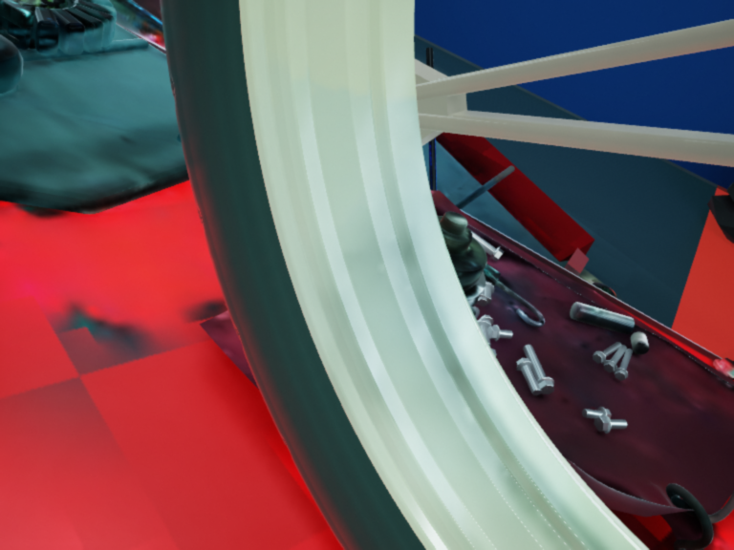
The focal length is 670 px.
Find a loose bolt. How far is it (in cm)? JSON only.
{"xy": [529, 377], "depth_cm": 42.9}
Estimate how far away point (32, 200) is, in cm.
41.8
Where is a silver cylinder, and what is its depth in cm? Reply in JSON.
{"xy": [611, 320], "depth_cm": 50.6}
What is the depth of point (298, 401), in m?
0.24
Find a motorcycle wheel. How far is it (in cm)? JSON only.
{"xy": [339, 150], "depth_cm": 21.7}
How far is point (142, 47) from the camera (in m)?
0.63
